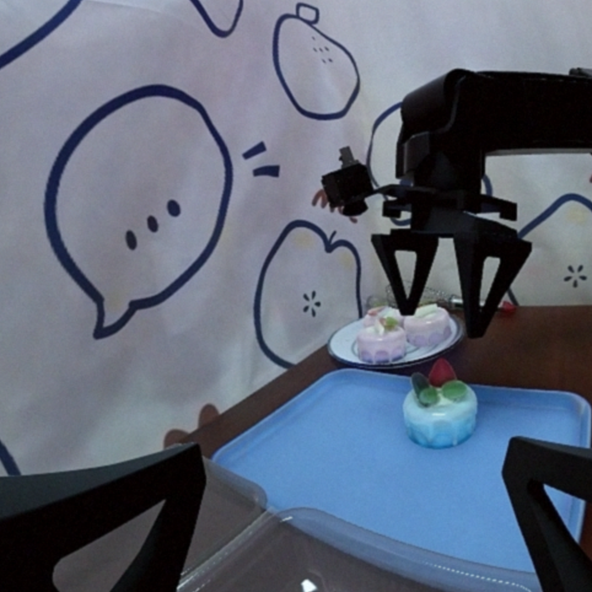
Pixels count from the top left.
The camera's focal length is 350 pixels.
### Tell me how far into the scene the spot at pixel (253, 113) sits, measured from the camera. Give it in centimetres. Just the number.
43.5

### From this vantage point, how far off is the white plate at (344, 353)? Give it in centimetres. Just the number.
48.6

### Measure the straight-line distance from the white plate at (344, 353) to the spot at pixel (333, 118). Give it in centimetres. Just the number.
41.3

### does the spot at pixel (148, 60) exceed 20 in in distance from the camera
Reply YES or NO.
NO.

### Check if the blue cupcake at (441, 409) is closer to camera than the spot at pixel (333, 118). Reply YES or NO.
YES.

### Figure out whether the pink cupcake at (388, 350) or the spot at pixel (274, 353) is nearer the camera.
pink cupcake at (388, 350)

